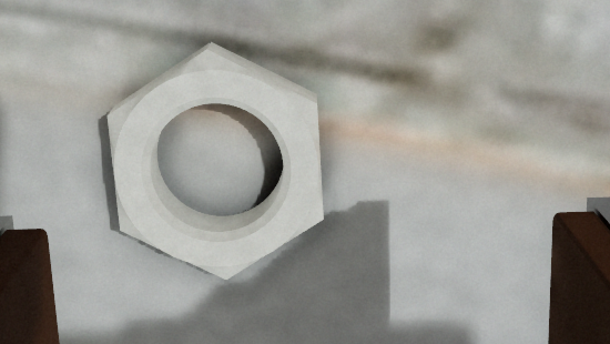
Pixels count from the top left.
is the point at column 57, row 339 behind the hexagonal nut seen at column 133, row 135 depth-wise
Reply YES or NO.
NO.

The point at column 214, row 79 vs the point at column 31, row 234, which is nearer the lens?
The point at column 31, row 234.

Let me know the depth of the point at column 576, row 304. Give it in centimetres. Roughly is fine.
8 cm.

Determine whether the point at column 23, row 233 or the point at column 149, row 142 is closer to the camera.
The point at column 23, row 233.

